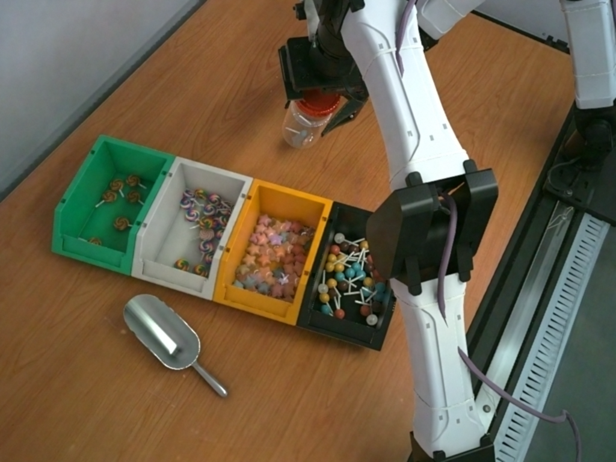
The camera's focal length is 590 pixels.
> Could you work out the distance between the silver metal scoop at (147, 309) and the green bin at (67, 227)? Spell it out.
One hundred seventy-four millimetres
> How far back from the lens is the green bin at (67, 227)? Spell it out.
Eight hundred forty-eight millimetres
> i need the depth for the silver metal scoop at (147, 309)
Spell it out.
Eight hundred four millimetres
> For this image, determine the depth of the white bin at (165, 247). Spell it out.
Eight hundred eighty-seven millimetres
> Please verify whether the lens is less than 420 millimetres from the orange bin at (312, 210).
No
